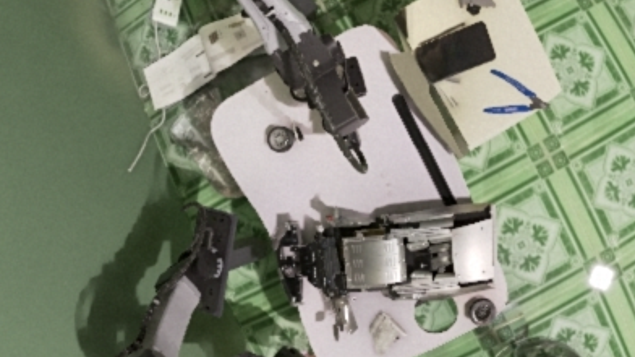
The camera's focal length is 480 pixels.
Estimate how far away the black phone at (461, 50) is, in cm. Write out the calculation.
Real span ≈ 14.5 cm
Edge pixels: (419, 67), (490, 39)
Span in pixels = sqrt((490 - 419)^2 + (67 - 39)^2) = 76 px
Depth = focal length * real span / span in pixels = 480 * 14.5 / 76 = 91.6 cm
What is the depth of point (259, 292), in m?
1.159
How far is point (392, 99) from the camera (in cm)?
87.4
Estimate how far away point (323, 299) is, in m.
0.870
